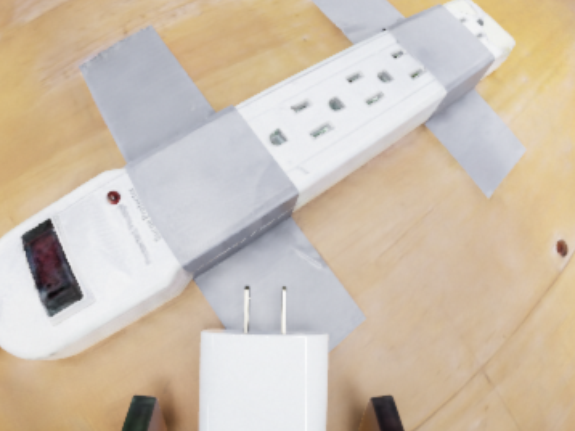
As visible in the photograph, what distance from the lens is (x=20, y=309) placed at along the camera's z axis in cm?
10.3

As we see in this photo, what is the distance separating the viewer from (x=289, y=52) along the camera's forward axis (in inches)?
7.13

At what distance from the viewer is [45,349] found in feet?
0.335

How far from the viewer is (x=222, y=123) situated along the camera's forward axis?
0.433 feet

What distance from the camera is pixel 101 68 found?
0.550 feet

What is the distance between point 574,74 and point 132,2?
314mm

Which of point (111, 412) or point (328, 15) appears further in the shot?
point (328, 15)

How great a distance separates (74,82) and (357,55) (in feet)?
0.477

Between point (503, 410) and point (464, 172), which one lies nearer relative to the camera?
point (503, 410)

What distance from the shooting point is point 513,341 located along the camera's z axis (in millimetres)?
145

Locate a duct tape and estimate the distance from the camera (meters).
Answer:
(195,208), 0.122 meters

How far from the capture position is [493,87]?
7.44 inches

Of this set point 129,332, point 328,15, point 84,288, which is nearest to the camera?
point 84,288

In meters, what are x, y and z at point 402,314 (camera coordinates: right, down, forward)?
(0.048, 0.041, 0.145)

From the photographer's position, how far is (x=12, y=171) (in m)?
0.147

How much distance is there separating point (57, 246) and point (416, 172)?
15.2cm

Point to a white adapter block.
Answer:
(243, 412)

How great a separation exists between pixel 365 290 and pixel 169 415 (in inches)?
3.63

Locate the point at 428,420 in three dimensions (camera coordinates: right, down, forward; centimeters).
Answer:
(5.9, 8.6, 13.2)
